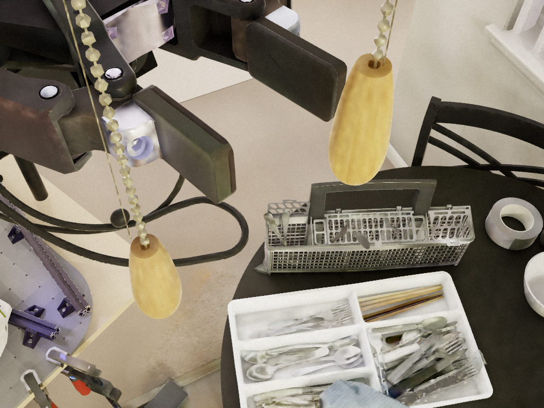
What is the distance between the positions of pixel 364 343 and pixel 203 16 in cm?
116.4

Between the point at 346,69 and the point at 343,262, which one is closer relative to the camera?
the point at 346,69

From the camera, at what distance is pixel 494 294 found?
141.6 cm

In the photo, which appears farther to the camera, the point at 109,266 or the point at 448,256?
the point at 448,256

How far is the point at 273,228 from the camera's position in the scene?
1.341m

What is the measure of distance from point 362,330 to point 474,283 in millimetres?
309

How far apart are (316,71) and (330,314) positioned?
1.218 meters

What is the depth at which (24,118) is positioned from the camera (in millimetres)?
180

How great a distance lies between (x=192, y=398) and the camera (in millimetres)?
2001

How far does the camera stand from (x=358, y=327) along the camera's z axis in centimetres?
132.0

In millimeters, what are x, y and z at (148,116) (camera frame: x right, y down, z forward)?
(-36, -25, 181)

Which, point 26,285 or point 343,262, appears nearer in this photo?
point 26,285

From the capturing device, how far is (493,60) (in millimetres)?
1807

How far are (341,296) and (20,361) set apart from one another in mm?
671

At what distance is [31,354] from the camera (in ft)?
3.756

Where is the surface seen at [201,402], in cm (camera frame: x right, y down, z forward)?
(-22.7, 63.6, 199.2)

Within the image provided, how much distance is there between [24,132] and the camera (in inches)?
7.31
